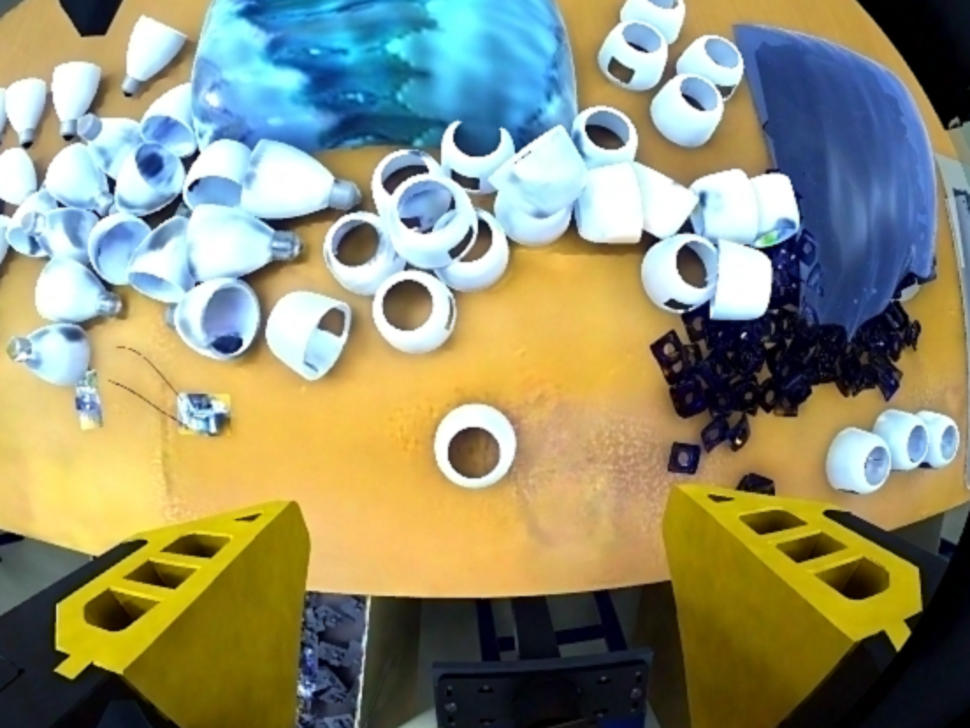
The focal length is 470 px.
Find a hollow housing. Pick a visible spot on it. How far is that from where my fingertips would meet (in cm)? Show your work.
Where the fingertips would meet: pixel (485, 515), depth ≈ 9.5 cm
Hollow housing: pixel (313, 356), depth ≈ 38.9 cm
Forward = object depth - fingertip depth = 38.9 - 9.5 = 29.4 cm
Right of the fingertips ≈ -13.7 cm
Down from the fingertips ≈ -3.5 cm
Straight-line distance = √(forward² + right² + down²) = √(29.4² + (-13.7)² + (-3.5)²) = 32.6 cm
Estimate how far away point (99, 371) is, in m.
0.405
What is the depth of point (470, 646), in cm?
108.5
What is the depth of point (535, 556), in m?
0.384
